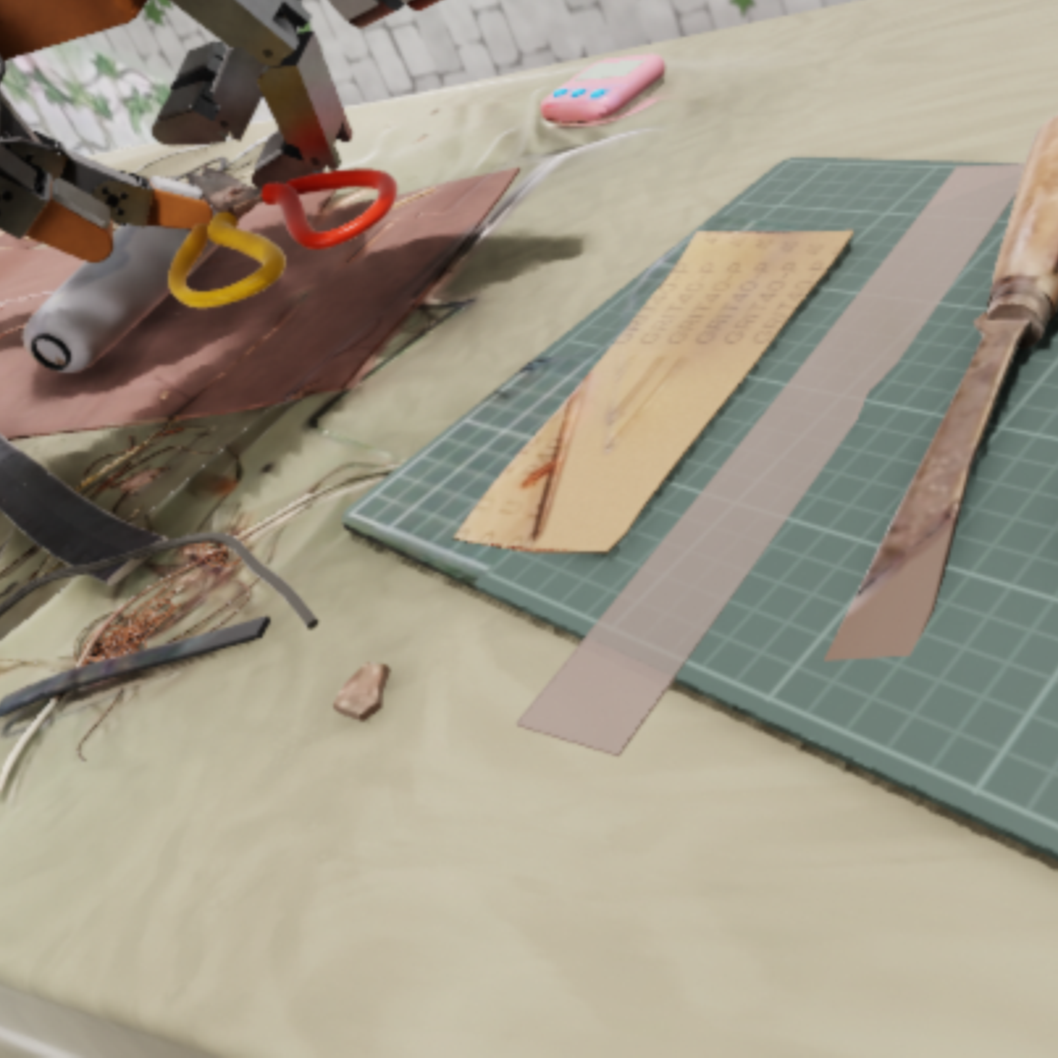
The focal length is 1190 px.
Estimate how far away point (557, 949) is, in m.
0.279
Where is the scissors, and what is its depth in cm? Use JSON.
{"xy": [227, 203], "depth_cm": 61.1}
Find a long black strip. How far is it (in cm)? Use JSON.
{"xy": [56, 515], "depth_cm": 53.2}
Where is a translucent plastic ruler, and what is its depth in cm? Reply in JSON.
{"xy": [736, 515], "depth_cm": 37.9}
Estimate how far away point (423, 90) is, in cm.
100.7
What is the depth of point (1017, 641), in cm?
30.1
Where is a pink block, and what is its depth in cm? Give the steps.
Pixel: (634, 72)
Opposite edges: (552, 123), (654, 55)
Span in pixels = √((654 - 552)² + (123 - 55)²) = 123 px
Real span ≈ 8.1 cm
Depth = focal length × real span / span in pixels = 1190 × 8.1 / 123 = 78.4 cm
